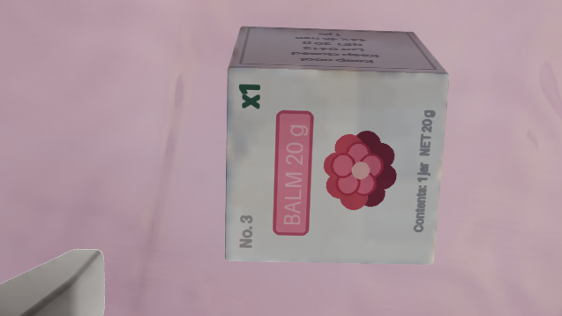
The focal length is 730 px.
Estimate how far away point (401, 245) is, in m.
0.155
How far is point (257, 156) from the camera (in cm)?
14.9
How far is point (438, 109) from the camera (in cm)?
14.8
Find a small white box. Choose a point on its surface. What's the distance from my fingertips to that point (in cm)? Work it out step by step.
Where the fingertips would meet: pixel (344, 290), depth: about 10.9 cm
Small white box: pixel (363, 96), depth: about 14.7 cm
Ahead = object depth - fingertip depth = 14.7 - 10.9 = 3.8 cm
Right of the fingertips: about 0.6 cm
Down from the fingertips: about -2.7 cm
Distance = sqrt(ahead^2 + right^2 + down^2) = sqrt(3.8^2 + 0.6^2 + (-2.7)^2) = 4.7 cm
